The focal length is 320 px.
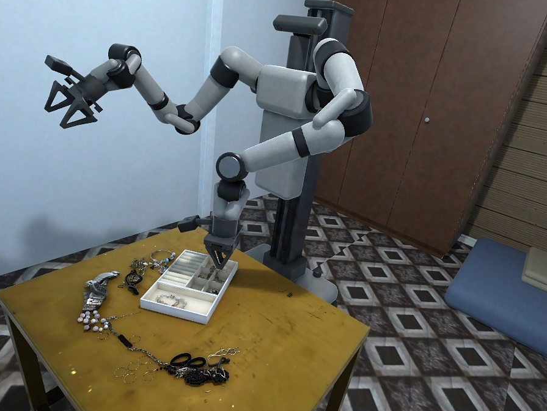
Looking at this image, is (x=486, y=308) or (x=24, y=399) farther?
(x=486, y=308)

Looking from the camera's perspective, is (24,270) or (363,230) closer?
(24,270)

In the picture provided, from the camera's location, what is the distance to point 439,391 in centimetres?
120.3

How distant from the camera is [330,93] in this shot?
0.89m

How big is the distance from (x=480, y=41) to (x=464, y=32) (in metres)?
0.10

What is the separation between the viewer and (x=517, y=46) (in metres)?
1.59

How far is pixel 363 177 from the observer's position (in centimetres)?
231.4

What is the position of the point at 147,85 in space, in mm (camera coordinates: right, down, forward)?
(-362, -347, 956)

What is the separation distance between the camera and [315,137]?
0.66 meters

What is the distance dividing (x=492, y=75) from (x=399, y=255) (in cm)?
115.6

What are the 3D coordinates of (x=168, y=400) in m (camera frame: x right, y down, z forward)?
(-0.176, 0.330, 0.550)

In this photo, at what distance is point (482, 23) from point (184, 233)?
72.66 inches

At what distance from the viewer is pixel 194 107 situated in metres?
1.09

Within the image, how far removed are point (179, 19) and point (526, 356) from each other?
2.30 m

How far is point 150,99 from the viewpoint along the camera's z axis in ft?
3.26

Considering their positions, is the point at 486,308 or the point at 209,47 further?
the point at 209,47

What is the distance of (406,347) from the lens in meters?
1.39
